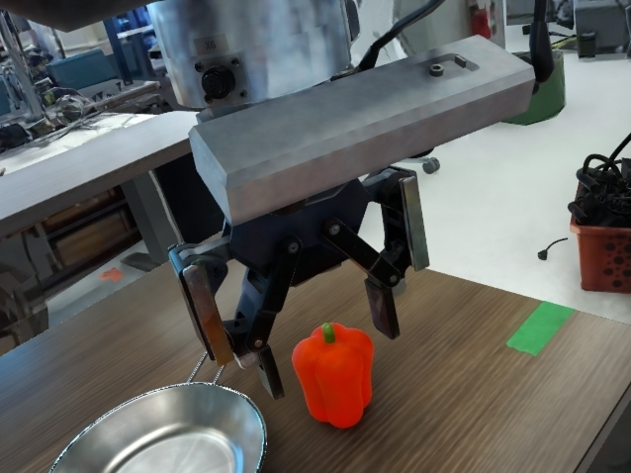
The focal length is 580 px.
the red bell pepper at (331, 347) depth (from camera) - 350 mm
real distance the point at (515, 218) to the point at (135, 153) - 1705 mm
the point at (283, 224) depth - 303 mm
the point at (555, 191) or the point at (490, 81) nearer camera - The point at (490, 81)
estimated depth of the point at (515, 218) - 2021 mm
